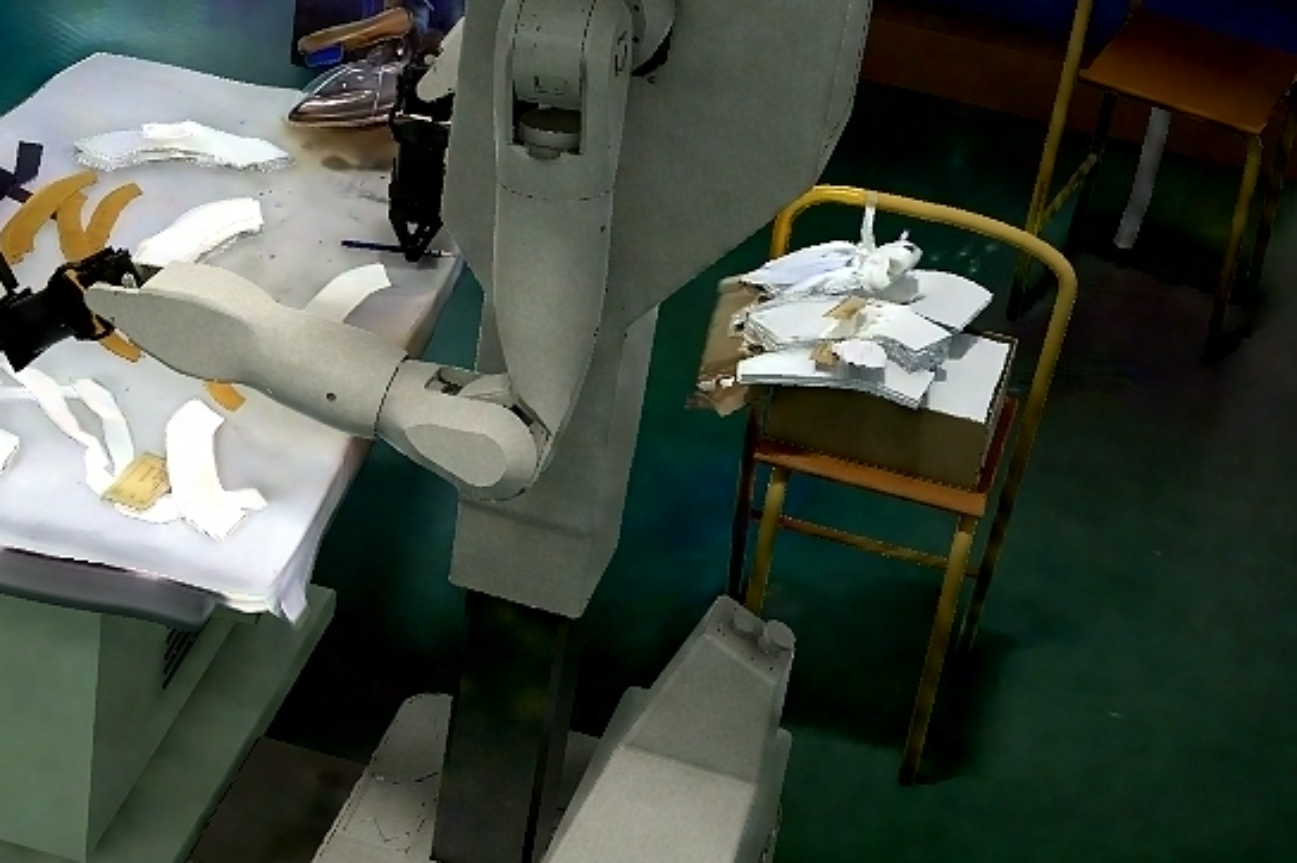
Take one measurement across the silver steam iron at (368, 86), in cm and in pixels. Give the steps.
Real span ≈ 13.4 cm
Edges: (348, 24), (379, 121)
Span in the image = √((379 - 348)² + (121 - 24)²) = 102 px
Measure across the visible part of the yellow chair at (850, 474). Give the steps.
Real span ≈ 39.2 cm
Edges: (741, 443), (1007, 519)
Span in the image = √((1007 - 741)² + (519 - 443)²) = 277 px
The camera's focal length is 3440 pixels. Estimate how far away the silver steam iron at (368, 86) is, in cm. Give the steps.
Distance from the camera = focal length × real span / span in the image = 3440 × 13.4 / 102 = 451.9 cm
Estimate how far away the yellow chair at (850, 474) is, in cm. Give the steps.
Distance from the camera = focal length × real span / span in the image = 3440 × 39.2 / 277 = 486.8 cm
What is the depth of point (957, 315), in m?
4.61
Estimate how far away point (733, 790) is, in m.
3.93
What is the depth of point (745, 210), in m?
3.50
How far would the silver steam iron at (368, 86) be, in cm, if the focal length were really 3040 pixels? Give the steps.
Distance from the camera = focal length × real span / span in the image = 3040 × 13.4 / 102 = 399.4 cm
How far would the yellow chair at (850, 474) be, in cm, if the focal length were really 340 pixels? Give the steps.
Distance from the camera = focal length × real span / span in the image = 340 × 39.2 / 277 = 48.1 cm
